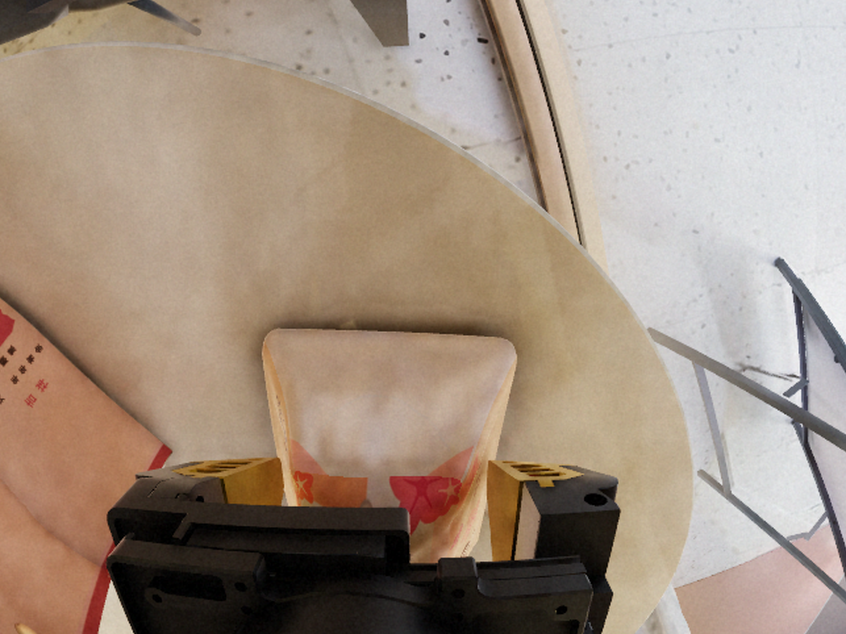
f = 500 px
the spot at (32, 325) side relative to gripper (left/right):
left
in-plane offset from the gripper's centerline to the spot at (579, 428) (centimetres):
right 8.4; up 0.9
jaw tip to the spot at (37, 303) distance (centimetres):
16.8
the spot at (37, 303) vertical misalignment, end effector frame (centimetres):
up 7.2
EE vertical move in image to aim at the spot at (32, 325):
up
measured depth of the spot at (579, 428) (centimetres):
20.8
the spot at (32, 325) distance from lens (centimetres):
17.3
